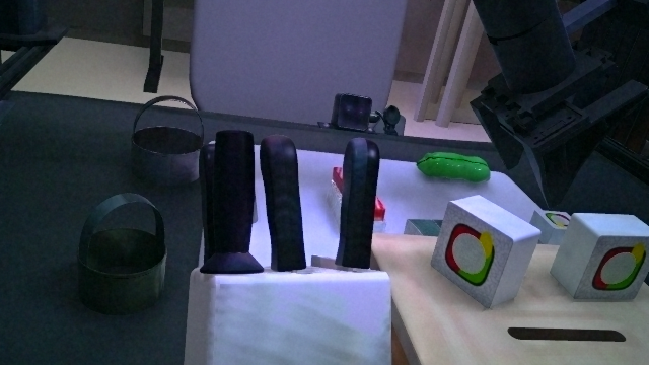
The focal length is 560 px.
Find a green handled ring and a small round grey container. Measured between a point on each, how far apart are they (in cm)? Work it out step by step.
Green handled ring: at (110, 288), depth ≈ 35.2 cm
Small round grey container: at (155, 150), depth ≈ 57.7 cm
Gap in the image plane ≈ 10.7 cm
Depth gap = 57.7 − 35.2 = 22.5 cm
Straight-line distance = √(gap in the image plane² + depth gap²) = √(10.7² + 22.5²) = 24.9 cm
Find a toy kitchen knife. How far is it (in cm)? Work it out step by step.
Location: (286, 162)
Edge pixels: (276, 134), (287, 271)
Size in pixels = √((287 − 276)² + (271 − 134)²) = 137 px
True size ≈ 5.3 cm
Distance from the camera = focal length × true size / size in pixels = 560 × 5.3 / 137 = 21.7 cm
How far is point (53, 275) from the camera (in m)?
0.39
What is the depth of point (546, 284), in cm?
27.8
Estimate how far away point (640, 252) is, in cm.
26.5
